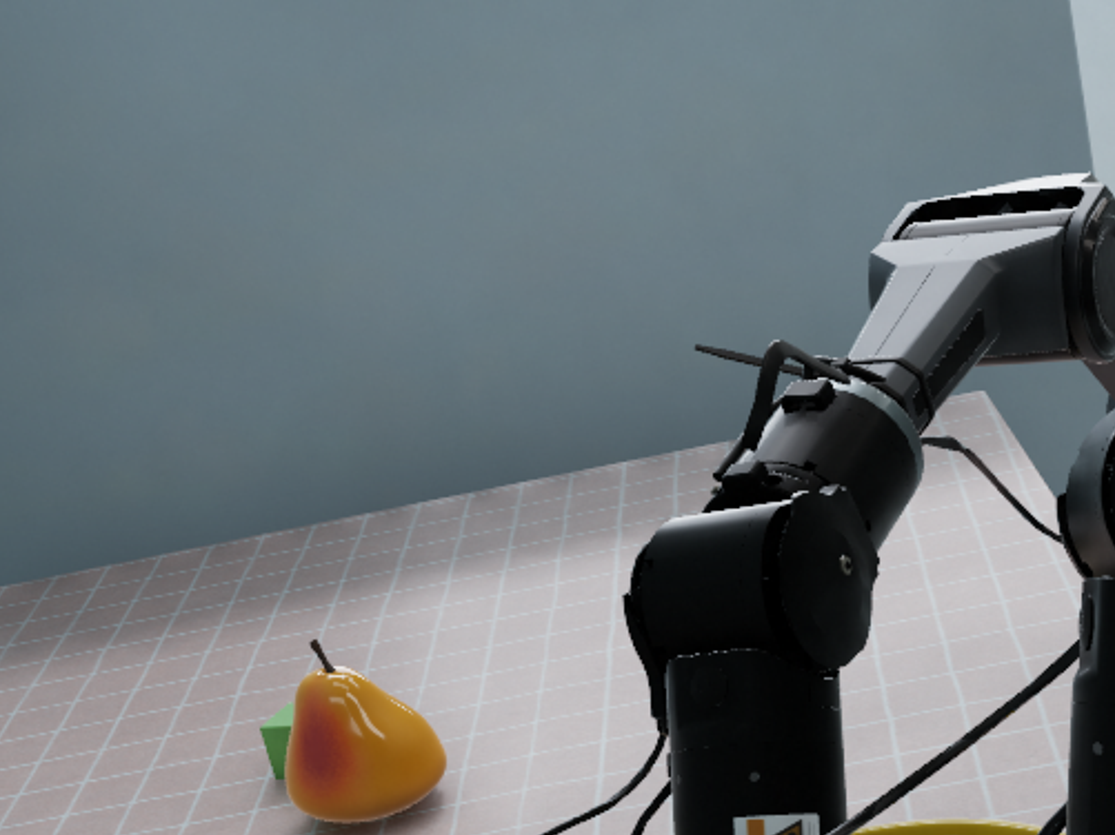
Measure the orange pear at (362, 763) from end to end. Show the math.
Real size ≈ 7.8 cm
Opposite edges: (293, 714), (417, 802)
Apparent size = sqrt((417 - 293)^2 + (802 - 714)^2) = 152 px
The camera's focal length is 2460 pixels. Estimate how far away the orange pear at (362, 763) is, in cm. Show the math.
Depth = focal length * real size / apparent size = 2460 * 7.8 / 152 = 126.2 cm
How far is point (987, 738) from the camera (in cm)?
125.8
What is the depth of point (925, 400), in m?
0.89
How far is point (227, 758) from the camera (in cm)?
142.0
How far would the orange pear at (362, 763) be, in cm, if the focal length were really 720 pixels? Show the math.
Depth = focal length * real size / apparent size = 720 * 7.8 / 152 = 36.9 cm
